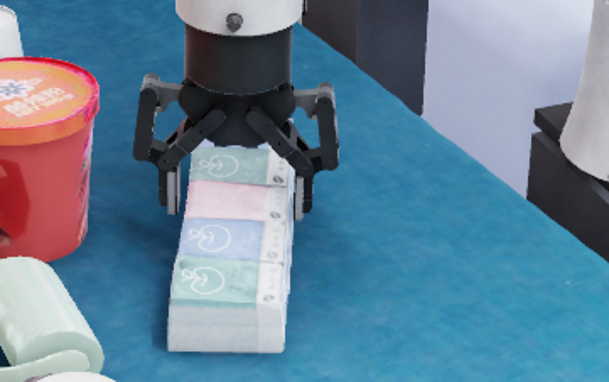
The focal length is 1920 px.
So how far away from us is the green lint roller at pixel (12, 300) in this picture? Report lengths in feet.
4.2 ft.
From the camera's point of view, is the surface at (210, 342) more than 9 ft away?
No.
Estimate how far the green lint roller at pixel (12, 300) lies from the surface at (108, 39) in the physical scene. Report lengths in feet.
1.7 ft.
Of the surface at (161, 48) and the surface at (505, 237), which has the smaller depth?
The surface at (505, 237).
